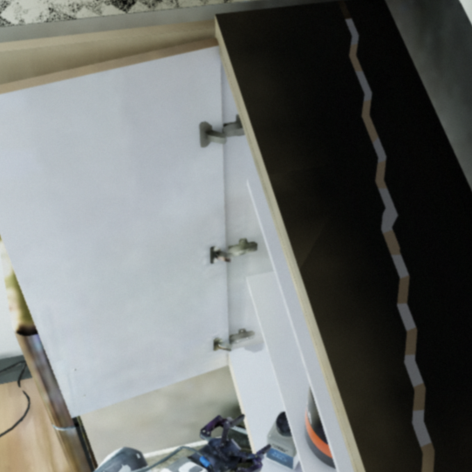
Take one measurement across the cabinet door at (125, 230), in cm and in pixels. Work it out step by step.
True size ≈ 40.9 cm
Edge pixels: (8, 257), (224, 209)
Size in the image = √((224 − 8)² + (257 − 209)²) = 221 px
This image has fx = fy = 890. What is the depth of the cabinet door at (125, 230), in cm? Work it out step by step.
Distance = focal length × true size ÷ size in the image = 890 × 40.9 ÷ 221 = 164.7 cm
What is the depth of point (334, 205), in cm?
122.4
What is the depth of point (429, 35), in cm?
131.2
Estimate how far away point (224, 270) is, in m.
1.93
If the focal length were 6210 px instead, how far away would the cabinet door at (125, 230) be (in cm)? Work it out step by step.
Distance = focal length × true size ÷ size in the image = 6210 × 40.9 ÷ 221 = 1149.3 cm
